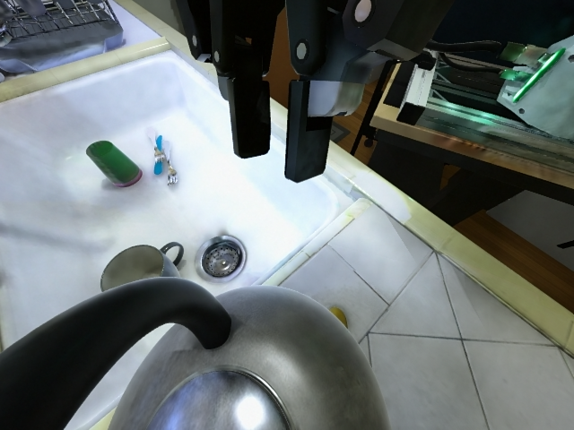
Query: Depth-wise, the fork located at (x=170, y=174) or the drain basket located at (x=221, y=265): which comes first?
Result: the drain basket
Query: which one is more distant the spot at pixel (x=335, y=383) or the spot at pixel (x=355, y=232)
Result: the spot at pixel (x=355, y=232)
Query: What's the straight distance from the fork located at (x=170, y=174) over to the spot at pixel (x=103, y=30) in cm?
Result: 48.0 cm
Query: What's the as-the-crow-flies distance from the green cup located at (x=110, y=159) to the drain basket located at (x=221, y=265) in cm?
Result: 36.8 cm
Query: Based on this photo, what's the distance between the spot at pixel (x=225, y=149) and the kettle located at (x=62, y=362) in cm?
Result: 62.7 cm
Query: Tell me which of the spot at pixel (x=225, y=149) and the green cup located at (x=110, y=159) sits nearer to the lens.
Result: the green cup located at (x=110, y=159)
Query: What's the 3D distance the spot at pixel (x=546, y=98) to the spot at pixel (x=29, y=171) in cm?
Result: 103.9 cm
